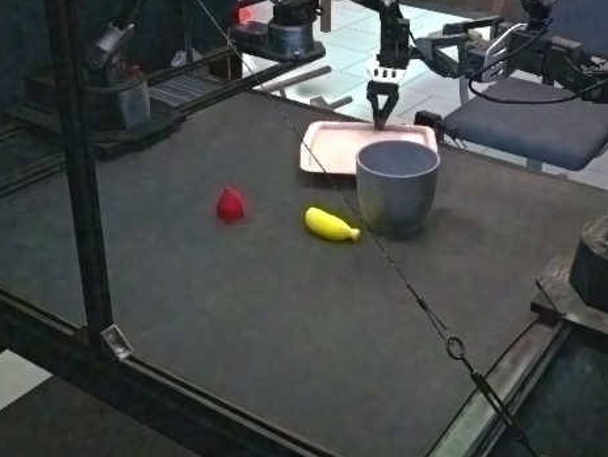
In this picture, how far from the camera is the spot at (87, 76)?
148.6 centimetres
Can you tell if the spot at (469, 258) is closer to the camera than the spot at (497, 166)? Yes or no?
Yes
Compute the depth of the spot at (332, 272) in camera coordinates.
113.9 centimetres
In the actual world, the grey round bin at (401, 179) is how far from the spot at (87, 76)?
64.9 centimetres
What's the camera depth reading for the grey round bin at (401, 179)?
114.0 centimetres
Give the depth of the spot at (134, 246) relative to the camera.
120.6 centimetres
The spot at (130, 276) — depth?
114.2 centimetres
does the spot at (367, 252) exceed 200 centimetres in distance from the camera
Yes or no?
No
